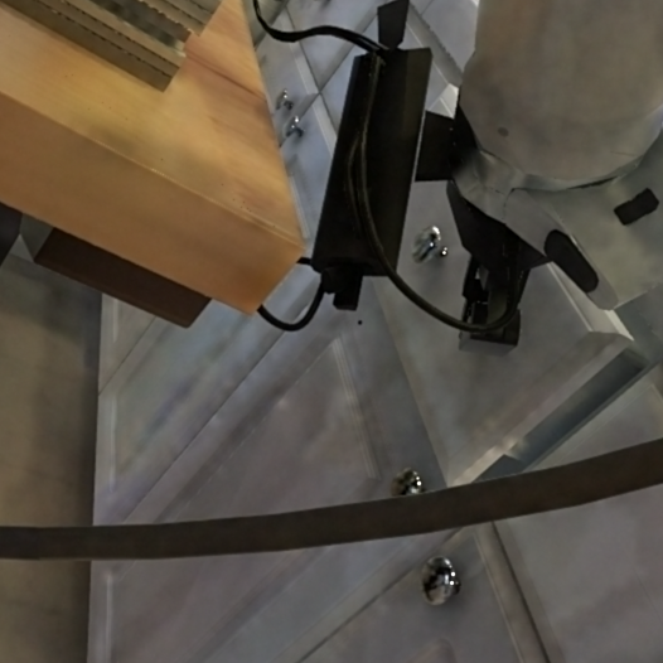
how far away is the spot at [552, 88] from the camera in this shot
In inches, please. A rough figure will do.
13 inches
distance camera the spot at [247, 415]
In inches, please. A rough figure will do.
36 inches
How far off is the spot at [366, 488] from whoever took this picture, in inches? A rough figure will do.
28 inches
Of the spot at [591, 114] and the spot at [54, 144], which sits deeper in the scene?
the spot at [591, 114]
Which is further into the scene, the spot at [246, 66] or the spot at [90, 643]?
the spot at [90, 643]
distance the spot at [246, 66] and the spot at [247, 415]
In inches, please. A rough figure will do.
23 inches
